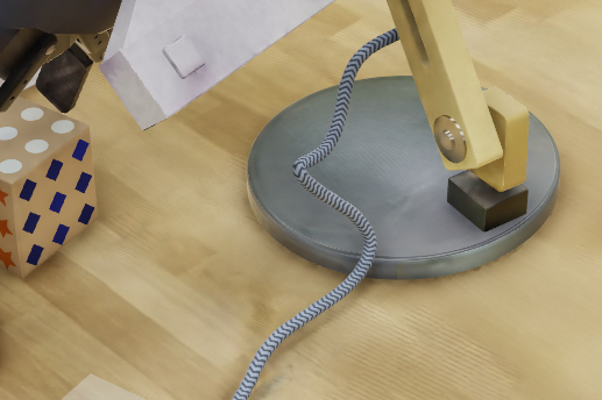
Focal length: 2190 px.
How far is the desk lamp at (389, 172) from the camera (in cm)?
103.5
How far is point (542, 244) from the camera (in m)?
0.995
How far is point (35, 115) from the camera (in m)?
1.017
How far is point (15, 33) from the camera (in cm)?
90.4
